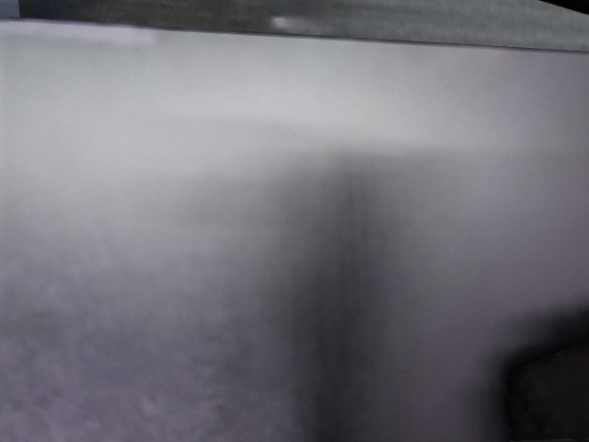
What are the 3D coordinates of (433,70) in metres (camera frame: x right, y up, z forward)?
(0.028, 0.030, 0.104)

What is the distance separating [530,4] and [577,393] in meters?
0.949

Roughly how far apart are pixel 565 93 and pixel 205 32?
0.074 meters

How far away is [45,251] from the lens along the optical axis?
0.113 meters

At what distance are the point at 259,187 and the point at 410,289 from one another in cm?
4.2

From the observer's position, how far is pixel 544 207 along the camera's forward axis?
0.114 m

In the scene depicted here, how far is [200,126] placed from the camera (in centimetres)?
10.6

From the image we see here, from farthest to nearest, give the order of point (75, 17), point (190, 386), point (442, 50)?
point (75, 17), point (190, 386), point (442, 50)

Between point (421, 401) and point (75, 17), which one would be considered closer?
point (421, 401)

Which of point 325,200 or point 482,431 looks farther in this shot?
point 482,431

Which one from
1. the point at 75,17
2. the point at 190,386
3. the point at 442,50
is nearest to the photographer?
the point at 442,50

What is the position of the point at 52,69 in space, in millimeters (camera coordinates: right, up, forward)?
(-47, 30, 101)

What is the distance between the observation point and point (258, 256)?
11.5 cm

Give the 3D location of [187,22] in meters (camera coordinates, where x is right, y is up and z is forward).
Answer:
(-0.183, 0.339, 0.884)

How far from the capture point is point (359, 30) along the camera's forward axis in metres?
0.898

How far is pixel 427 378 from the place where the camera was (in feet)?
0.418

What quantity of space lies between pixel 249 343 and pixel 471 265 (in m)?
0.055

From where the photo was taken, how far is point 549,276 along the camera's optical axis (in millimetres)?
120

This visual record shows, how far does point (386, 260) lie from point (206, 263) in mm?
41

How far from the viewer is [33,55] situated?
10.0cm

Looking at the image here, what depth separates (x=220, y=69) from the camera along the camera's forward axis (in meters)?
0.102

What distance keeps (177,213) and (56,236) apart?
0.088 ft

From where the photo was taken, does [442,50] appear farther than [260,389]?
No
